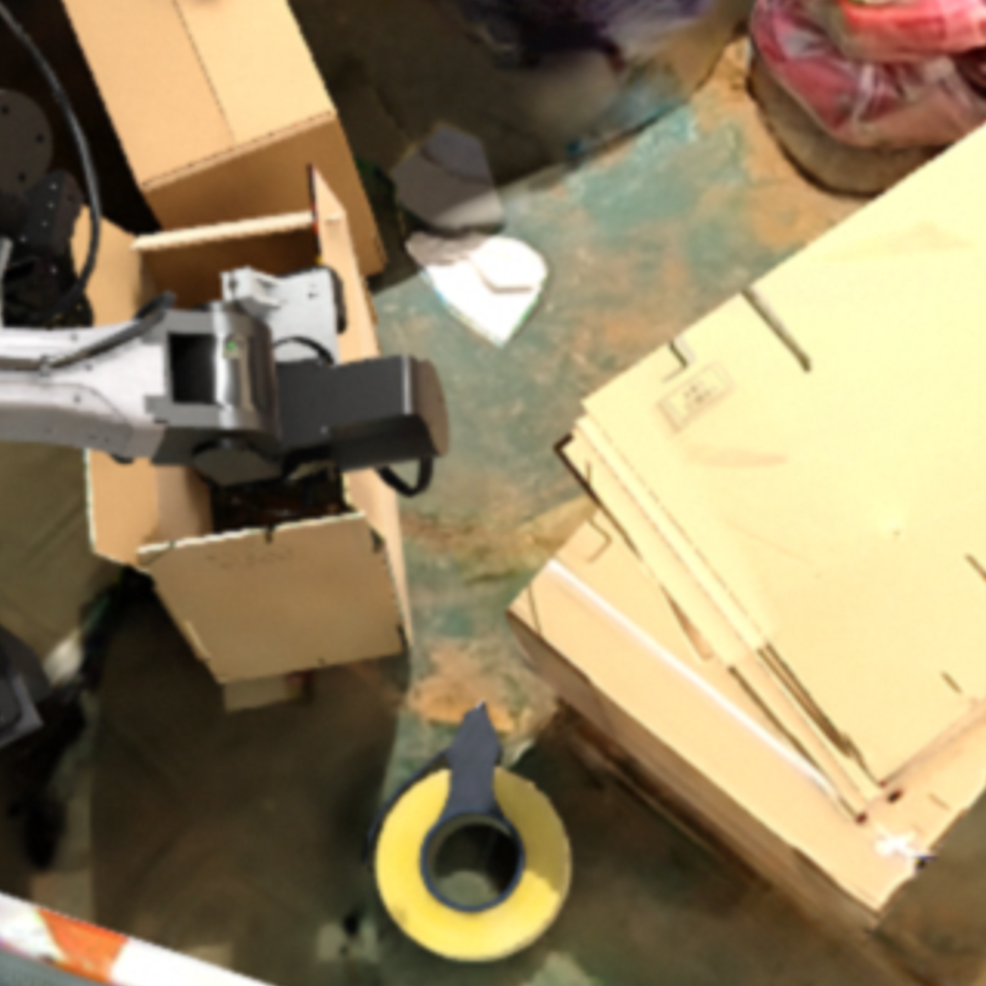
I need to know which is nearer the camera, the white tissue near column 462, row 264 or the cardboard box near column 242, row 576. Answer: cardboard box
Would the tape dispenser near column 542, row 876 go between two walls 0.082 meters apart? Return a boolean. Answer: False
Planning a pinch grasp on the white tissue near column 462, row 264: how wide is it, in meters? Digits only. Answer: 0.09
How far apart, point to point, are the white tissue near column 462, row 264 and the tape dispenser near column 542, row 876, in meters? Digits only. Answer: 0.53
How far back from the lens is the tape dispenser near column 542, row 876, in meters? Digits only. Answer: 1.52
